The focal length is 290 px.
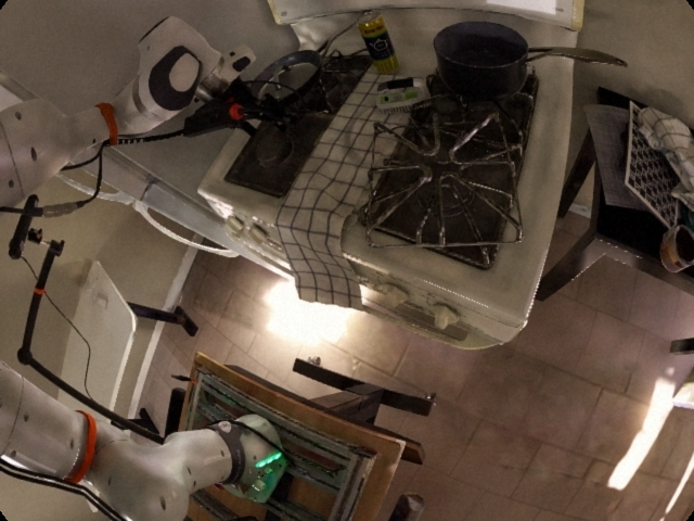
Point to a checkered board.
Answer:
(652, 168)

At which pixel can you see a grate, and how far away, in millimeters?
(436, 123), 397 millimeters

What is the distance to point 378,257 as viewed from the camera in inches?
16.82

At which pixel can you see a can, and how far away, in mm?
[383, 59], 527 mm

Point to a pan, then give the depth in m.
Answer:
(293, 60), 0.633 m

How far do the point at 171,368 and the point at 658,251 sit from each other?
2468 mm

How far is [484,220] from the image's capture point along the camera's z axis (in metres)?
0.419

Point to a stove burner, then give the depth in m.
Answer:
(277, 138), 0.610 m

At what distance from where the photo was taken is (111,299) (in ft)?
3.402

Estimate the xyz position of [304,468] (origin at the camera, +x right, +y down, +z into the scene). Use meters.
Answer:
(-0.089, 0.433, 0.505)

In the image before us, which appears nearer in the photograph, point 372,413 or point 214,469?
point 214,469

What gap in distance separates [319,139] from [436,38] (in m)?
0.310

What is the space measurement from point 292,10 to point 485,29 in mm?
507

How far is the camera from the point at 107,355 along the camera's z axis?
3.071ft

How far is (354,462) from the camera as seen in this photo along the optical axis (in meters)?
0.477

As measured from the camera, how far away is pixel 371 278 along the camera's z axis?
1.673 feet

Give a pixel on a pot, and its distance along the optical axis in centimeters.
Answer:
(491, 74), 34.9 centimeters

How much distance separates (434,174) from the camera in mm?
438

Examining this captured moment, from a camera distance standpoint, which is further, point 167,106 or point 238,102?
point 238,102

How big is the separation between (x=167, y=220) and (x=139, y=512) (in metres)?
1.879

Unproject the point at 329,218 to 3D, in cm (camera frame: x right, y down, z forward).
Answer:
(-2.8, -6.6, 46.3)

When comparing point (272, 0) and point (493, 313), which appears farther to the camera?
point (272, 0)

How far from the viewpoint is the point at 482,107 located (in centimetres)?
46.4
